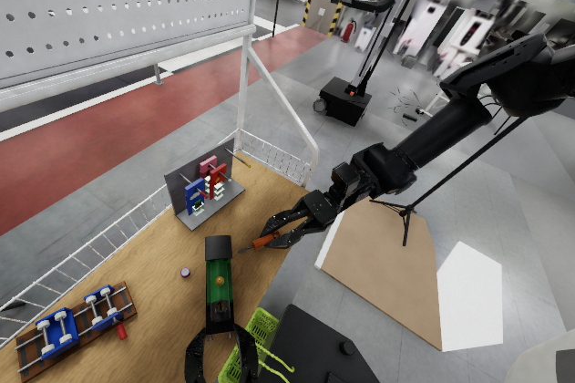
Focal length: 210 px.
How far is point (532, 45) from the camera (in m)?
0.323
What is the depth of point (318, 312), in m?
1.313
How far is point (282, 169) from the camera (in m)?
2.038
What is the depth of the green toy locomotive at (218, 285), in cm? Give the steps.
Real span ~ 13.8 cm
Endpoints: (218, 235), (219, 320)
Span in pixels = sqrt((219 - 218)**2 + (320 - 235)**2) = 85 px
Depth = focal length * real span / span in pixels = 210 * 13.8 / 85 = 34.1 cm
